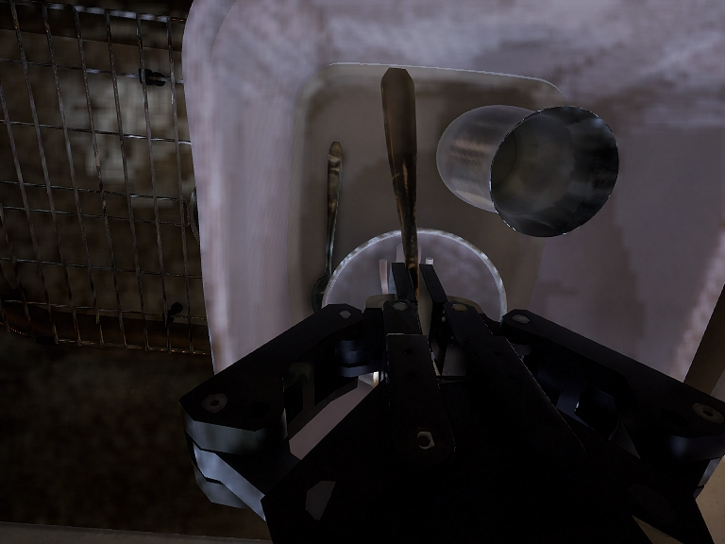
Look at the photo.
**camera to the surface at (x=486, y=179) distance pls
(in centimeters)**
24.3 centimeters.

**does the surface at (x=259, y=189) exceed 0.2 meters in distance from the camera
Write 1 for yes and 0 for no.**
1

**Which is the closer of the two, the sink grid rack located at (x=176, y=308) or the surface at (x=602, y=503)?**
The surface at (x=602, y=503).

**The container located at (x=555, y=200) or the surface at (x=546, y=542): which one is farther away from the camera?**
The container located at (x=555, y=200).

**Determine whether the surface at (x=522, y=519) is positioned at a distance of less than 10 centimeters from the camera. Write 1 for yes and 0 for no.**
1

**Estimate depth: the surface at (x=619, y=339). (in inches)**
11.2 inches.

